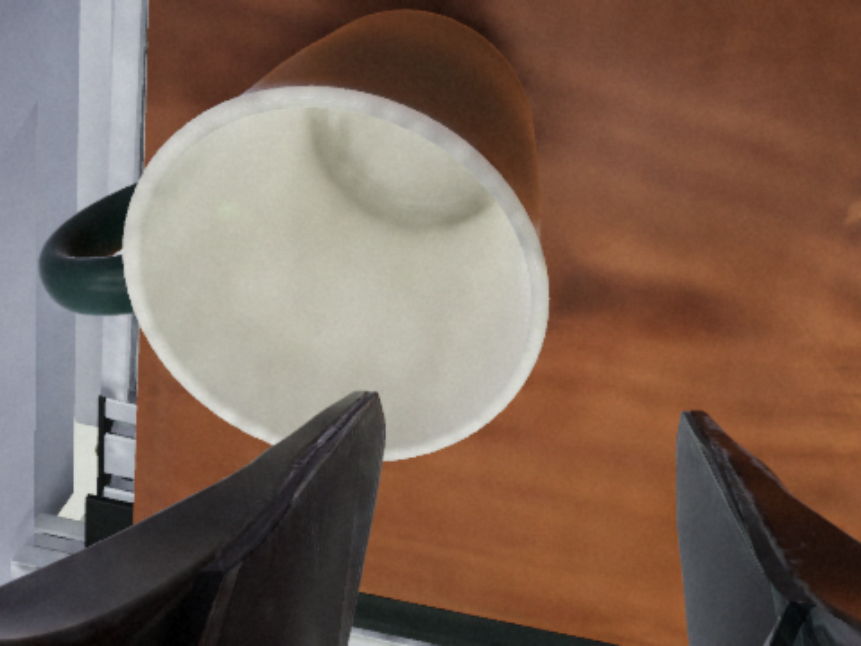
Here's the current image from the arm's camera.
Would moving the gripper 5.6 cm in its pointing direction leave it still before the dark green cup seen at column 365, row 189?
yes
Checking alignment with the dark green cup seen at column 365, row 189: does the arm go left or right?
Left, judging by the image.
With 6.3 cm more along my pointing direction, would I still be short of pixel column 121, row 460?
yes
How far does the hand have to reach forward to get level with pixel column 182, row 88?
Pixel column 182, row 88 is 14.6 cm ahead.
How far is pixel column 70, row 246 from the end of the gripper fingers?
I estimate 13.5 cm.
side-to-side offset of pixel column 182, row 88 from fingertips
Estimate: 11.2 cm left.
